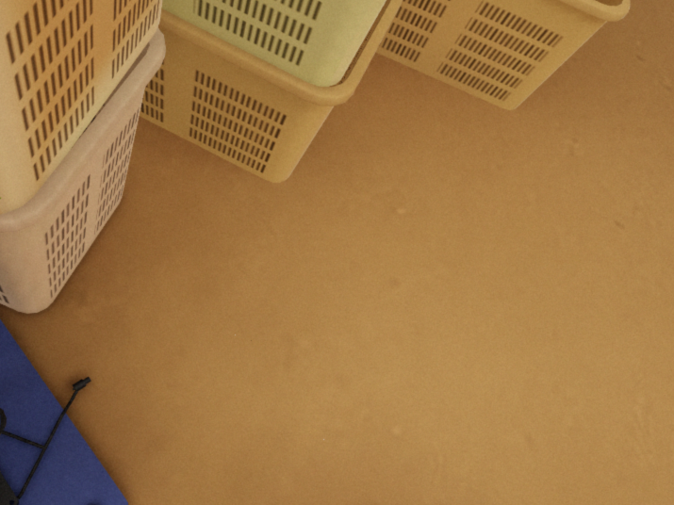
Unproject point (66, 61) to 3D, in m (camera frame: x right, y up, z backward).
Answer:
(-0.265, 0.188, -0.565)

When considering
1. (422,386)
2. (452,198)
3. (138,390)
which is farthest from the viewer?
(452,198)

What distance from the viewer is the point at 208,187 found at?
1.16m

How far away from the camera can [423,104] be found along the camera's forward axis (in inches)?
58.30

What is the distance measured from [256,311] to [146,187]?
1.066ft

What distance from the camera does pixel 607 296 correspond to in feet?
4.42

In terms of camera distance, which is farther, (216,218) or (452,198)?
(452,198)

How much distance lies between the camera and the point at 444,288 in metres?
1.22

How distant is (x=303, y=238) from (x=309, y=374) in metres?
0.28

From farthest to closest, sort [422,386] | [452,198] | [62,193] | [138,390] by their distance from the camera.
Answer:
[452,198]
[422,386]
[138,390]
[62,193]

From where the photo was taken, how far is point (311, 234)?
1.18 m

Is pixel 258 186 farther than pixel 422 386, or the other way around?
pixel 258 186

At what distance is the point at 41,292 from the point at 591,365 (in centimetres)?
104.4

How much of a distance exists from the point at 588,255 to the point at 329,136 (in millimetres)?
649

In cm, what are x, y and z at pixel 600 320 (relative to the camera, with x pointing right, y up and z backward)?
(55.9, -14.6, -130.4)

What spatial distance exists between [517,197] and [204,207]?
0.74 meters

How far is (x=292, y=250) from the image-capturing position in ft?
3.76

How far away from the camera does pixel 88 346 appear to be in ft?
3.04

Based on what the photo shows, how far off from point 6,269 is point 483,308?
87.4cm

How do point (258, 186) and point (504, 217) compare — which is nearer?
point (258, 186)

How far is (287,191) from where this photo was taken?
1212mm

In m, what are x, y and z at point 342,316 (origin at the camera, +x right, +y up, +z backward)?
(0.010, -0.119, -1.107)

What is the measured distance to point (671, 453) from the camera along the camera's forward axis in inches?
46.76
